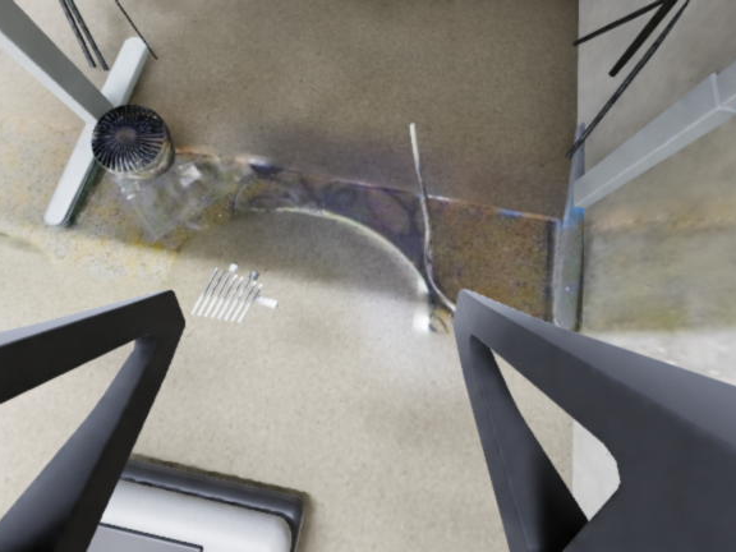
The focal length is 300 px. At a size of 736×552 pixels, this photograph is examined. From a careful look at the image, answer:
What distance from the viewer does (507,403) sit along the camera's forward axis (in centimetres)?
7.8

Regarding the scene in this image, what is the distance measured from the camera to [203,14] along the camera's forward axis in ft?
3.43

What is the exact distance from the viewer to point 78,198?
0.81 m

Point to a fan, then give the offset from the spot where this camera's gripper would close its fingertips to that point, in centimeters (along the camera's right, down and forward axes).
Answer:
[150,155], offset (-59.5, -34.6, 73.4)

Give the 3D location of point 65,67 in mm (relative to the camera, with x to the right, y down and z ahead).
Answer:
(-759, -522, 740)

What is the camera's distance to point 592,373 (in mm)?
44

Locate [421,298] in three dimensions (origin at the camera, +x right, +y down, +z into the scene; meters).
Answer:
(0.139, 0.061, 0.825)

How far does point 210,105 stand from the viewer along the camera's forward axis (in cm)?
95.0

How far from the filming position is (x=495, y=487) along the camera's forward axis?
7.4 cm

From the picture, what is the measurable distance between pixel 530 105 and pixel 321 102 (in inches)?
26.80

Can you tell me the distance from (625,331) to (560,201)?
0.42 m

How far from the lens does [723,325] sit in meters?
0.50

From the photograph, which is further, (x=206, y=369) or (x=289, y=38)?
(x=289, y=38)

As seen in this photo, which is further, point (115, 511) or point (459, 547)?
point (459, 547)

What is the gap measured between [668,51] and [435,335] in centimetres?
83.5

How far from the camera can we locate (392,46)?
1.05 metres

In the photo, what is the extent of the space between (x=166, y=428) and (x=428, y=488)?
0.63m

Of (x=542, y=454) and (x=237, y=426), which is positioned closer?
(x=542, y=454)
